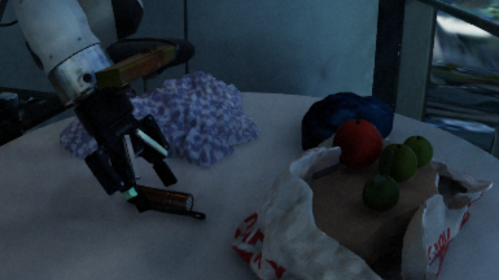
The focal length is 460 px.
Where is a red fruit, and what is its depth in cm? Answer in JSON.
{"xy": [358, 148], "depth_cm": 56.5}
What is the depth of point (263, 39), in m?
2.305
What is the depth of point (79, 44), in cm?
53.6
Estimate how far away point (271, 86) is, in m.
2.401
